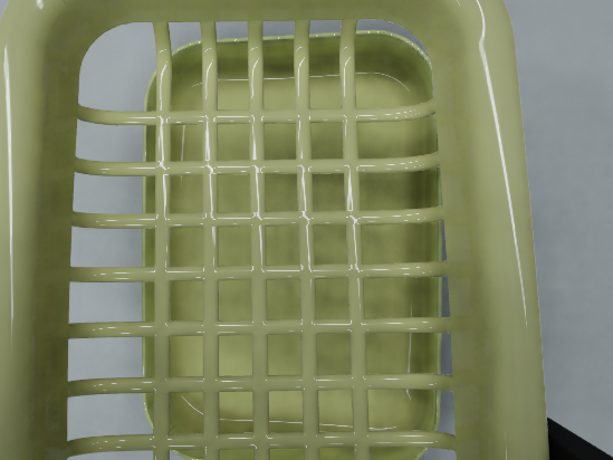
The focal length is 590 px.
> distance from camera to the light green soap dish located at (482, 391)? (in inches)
3.7 inches, roughly.
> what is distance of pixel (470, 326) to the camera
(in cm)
Looks like 9.8 centimetres.
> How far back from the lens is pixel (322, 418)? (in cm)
The depth is 18.1 centimetres.
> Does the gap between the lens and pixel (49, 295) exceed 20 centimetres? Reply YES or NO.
NO.
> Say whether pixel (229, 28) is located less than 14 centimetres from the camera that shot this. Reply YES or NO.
NO.
